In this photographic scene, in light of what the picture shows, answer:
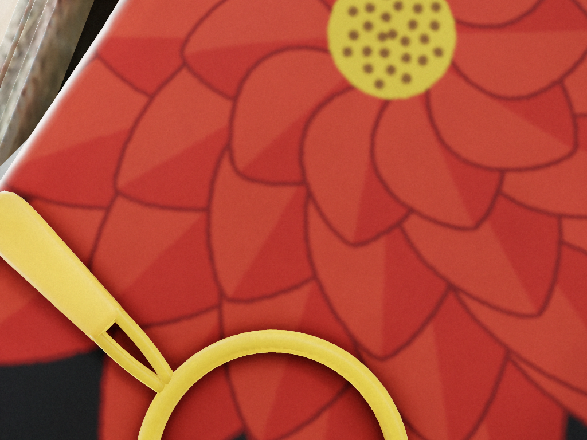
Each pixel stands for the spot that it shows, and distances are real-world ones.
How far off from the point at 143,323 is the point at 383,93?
0.073m

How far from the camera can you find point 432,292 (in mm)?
120

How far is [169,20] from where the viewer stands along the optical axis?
0.411 ft

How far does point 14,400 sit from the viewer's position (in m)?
0.119

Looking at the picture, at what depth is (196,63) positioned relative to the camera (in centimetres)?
12.2

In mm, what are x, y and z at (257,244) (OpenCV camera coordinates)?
(-8, 5, 119)

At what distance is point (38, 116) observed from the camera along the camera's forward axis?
221mm

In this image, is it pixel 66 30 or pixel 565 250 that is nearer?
pixel 565 250

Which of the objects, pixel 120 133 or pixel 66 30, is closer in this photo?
pixel 120 133

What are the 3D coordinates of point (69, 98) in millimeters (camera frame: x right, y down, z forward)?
(-51, -28, 125)

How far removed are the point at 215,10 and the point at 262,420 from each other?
3.63 inches

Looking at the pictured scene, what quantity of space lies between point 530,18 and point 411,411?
0.092 m

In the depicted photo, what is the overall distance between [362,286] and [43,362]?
0.072m

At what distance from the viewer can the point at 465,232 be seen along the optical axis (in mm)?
121

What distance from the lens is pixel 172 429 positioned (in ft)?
0.388

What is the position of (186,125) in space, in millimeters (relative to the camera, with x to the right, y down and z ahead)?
(-24, -21, 121)

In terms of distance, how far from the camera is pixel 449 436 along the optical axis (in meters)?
0.118

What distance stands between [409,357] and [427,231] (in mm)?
28

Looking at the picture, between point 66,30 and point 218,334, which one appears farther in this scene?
point 66,30

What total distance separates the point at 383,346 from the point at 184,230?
0.050 m

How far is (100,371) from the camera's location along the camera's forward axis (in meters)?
0.118
